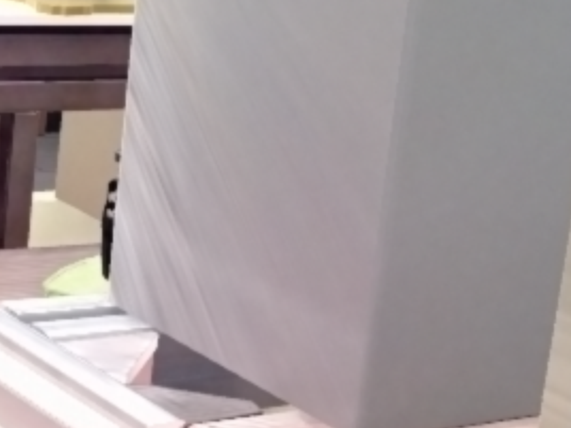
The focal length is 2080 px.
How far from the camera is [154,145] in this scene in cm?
74.0

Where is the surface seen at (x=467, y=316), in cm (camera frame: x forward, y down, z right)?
(67.1, 3.3, 5.9)

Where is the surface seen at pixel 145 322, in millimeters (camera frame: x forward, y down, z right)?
(752, 39, -50)

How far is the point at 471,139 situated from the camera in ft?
2.137

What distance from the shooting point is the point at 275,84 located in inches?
26.79

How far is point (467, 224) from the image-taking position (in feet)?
2.166

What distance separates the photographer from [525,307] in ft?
2.252

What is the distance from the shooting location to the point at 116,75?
1.078 meters

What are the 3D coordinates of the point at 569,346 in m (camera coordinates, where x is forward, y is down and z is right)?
(0.370, 0.023, 0.051)

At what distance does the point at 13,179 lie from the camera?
1044 mm

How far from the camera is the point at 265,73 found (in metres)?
0.685

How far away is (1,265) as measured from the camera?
940mm
